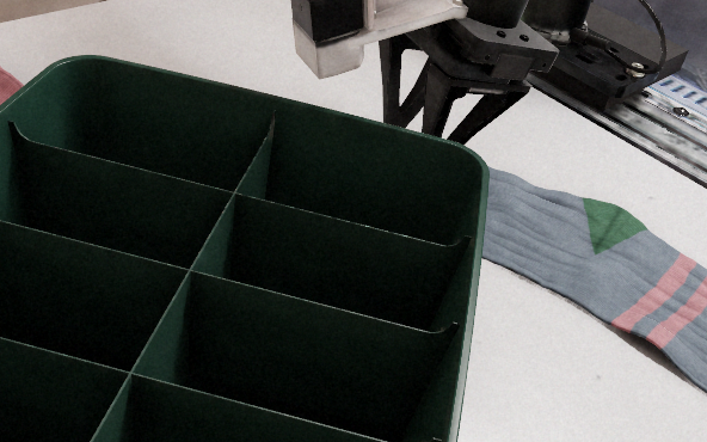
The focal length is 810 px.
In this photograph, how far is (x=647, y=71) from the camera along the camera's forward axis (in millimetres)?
620

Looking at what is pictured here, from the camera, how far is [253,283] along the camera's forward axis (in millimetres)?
421

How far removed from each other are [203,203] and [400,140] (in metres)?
0.11

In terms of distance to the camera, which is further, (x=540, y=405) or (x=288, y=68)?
(x=288, y=68)

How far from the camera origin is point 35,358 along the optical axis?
0.30m

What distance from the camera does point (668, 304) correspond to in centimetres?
47.4

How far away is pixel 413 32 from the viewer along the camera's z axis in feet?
1.54

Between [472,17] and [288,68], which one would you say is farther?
[288,68]

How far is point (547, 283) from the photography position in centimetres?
47.2

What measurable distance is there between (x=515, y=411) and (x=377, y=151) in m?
0.15

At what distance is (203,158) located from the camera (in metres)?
0.46

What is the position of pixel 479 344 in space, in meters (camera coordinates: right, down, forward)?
(0.067, 0.066, 0.431)

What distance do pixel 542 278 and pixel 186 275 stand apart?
226mm

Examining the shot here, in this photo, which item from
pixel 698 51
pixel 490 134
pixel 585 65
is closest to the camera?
pixel 490 134

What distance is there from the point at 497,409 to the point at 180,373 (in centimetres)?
15.4

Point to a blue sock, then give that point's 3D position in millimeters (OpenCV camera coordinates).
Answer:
(699, 327), at (198, 61, 463)

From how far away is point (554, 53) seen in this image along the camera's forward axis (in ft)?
1.50

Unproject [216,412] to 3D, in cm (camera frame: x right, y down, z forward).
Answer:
(-5.0, 7.1, 30.1)
